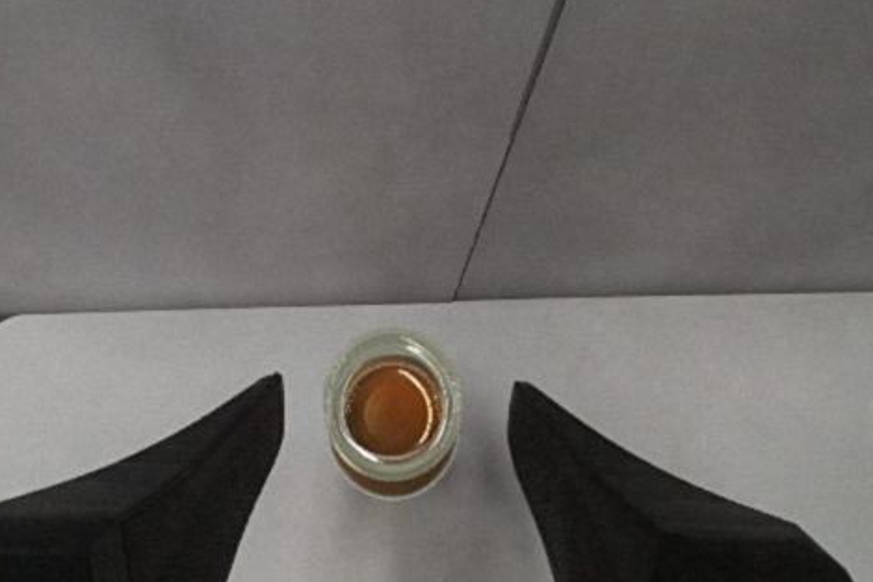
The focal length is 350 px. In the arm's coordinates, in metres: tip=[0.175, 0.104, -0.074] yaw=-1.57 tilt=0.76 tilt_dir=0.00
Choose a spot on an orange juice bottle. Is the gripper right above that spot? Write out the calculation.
Orange juice bottle: at (420, 406)
Where the gripper would land: (396, 408)
Error right in the image ≈ 0.009 m
Error up in the image ≈ 0.001 m
Image right, in the arm's axes = (cos(yaw), sin(yaw)) = (cos(-1.57), sin(-1.57)) = (0.001, -1.000)
Image up, in the arm's axes = (-sin(yaw), cos(yaw)) = (1.000, 0.001)
Move = error right × image right + error up × image up = 0.009 × (0.001, -1.000) + 0.001 × (1.000, 0.001) = (0.001, -0.009) m
Goal = tip + move = (0.175, 0.104) + (0.001, -0.009) = (0.176, 0.095) m
Distance to move = √(0.001² + (-0.009)²) = 0.009 m
Lined up (within 0.02 m)? 0.009 < 0.02, so yes
